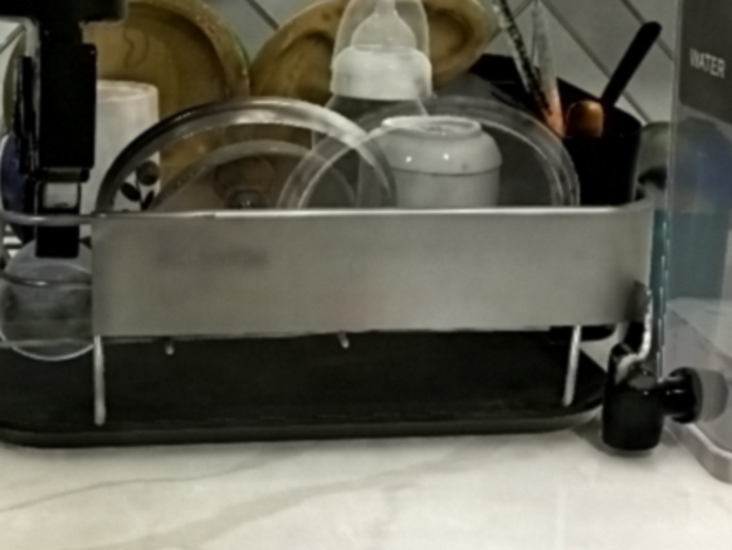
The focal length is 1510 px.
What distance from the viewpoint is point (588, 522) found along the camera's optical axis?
0.713 m

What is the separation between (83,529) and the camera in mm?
686

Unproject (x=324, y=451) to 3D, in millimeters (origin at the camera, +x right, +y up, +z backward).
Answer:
(-22, -92, -784)

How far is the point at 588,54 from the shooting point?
47.32 inches

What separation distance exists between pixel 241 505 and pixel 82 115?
0.199m

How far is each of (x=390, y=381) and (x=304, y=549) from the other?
0.202 metres

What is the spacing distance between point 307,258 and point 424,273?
6.0 cm

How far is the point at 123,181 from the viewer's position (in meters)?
0.738

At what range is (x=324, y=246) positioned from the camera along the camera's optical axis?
747 millimetres

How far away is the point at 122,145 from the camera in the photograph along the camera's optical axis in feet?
2.886

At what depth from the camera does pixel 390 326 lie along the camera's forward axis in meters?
0.764

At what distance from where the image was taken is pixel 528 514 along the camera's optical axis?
72.0 centimetres

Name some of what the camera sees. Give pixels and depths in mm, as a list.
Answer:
- dish rack (453,294): 766 mm

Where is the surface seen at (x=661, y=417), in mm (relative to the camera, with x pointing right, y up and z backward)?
(153, -74, -785)
